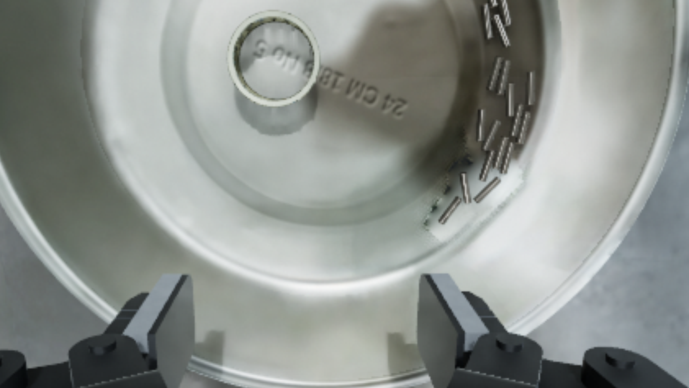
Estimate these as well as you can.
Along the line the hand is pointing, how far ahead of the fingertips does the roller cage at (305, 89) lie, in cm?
7.3 cm more.
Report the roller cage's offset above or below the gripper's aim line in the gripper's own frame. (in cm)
You need 5.3 cm up.
